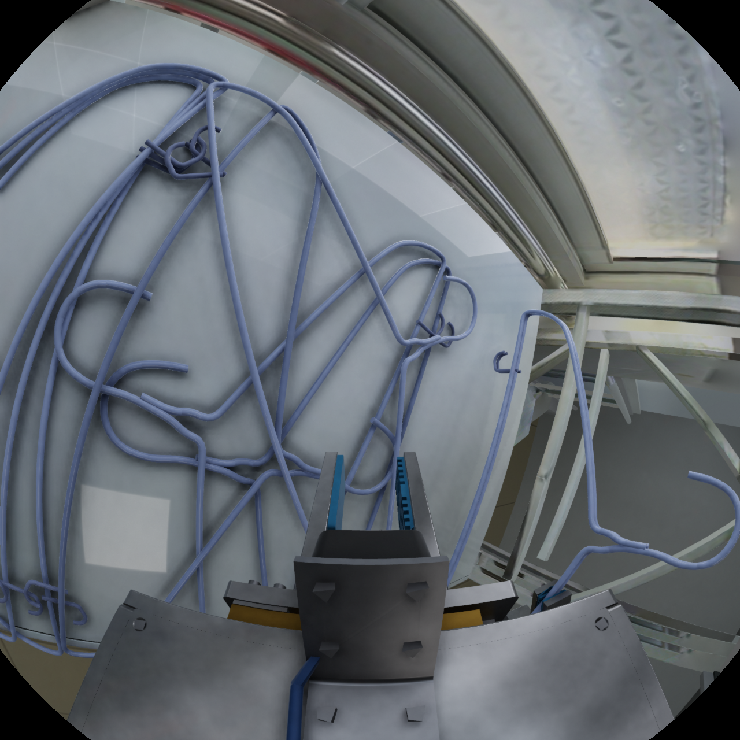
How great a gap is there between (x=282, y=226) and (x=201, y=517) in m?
0.202

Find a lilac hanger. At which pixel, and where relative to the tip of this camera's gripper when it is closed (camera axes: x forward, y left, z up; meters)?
(346, 222), offset (0.055, 0.017, 0.155)

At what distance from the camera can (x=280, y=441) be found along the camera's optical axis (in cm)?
20.2

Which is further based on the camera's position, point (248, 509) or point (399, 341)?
point (399, 341)

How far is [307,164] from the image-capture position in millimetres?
200

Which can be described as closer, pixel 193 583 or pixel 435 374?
pixel 193 583

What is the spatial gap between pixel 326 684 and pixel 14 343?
0.659 feet

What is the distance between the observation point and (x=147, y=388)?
0.512ft

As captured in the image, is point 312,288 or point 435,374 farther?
point 435,374

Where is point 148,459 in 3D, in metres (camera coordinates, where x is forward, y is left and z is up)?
(0.154, 0.133, -0.053)

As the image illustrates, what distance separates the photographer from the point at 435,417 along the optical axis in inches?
12.45

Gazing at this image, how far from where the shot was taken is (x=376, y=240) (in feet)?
0.811

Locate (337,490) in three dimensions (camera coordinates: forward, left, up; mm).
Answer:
(126, 14, -50)

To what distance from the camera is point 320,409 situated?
0.764 ft

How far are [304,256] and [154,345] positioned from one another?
0.110 metres

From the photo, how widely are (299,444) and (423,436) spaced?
0.134 m

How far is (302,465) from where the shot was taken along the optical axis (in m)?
0.213

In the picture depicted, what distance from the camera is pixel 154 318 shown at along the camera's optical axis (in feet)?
0.508
